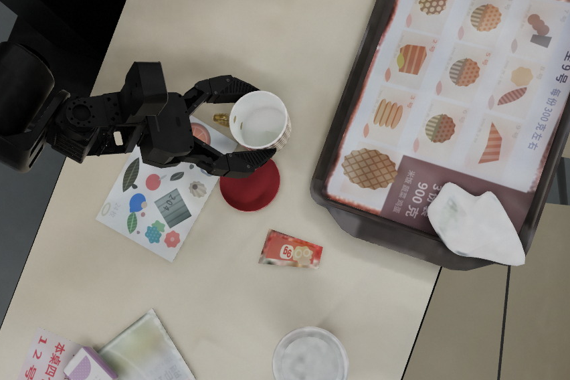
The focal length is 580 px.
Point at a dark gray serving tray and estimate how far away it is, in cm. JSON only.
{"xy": [376, 225], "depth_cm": 78.0}
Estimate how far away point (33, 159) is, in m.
0.70
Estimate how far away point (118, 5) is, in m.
1.32
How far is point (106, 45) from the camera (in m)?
1.33
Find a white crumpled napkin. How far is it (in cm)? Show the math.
Position in the image: (492, 225)
Endpoints: (471, 256), (486, 192)
Size in the image = sqrt((486 - 471)**2 + (256 - 192)**2) = 66 px
Actual size ~ 8.8 cm
Depth = focal length * actual size / size in the image = 580 * 8.8 / 66 = 77.3 cm
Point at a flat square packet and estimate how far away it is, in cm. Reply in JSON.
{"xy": [149, 373], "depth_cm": 83.9}
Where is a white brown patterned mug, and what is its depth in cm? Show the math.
Position in the image: (257, 116)
Endpoints: (236, 101), (286, 143)
Size in the image = sqrt((286 - 236)**2 + (143 - 101)**2) = 65 px
Actual size ~ 8.9 cm
Depth = focal length * actual size / size in the image = 580 * 8.9 / 65 = 79.4 cm
